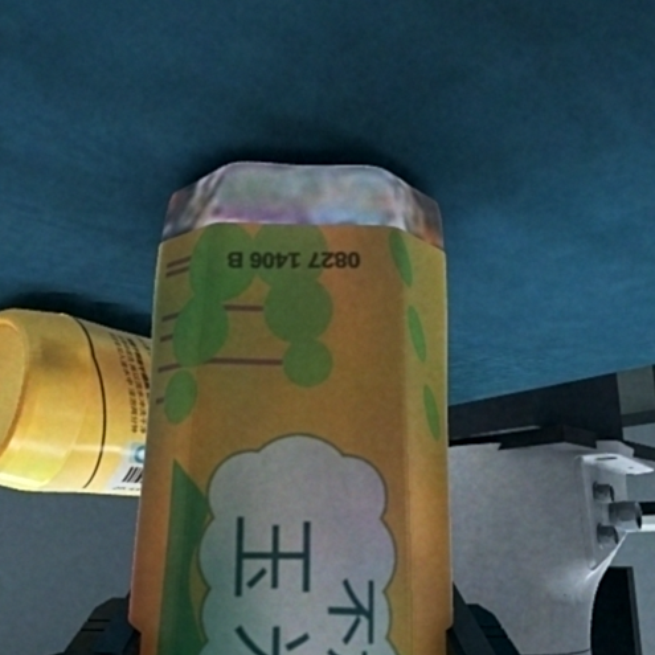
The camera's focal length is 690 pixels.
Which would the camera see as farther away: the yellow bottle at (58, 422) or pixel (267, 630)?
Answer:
yellow bottle at (58, 422)
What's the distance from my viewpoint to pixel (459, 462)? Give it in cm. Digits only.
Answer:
48.2
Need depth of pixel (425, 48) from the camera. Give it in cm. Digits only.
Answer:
11.1
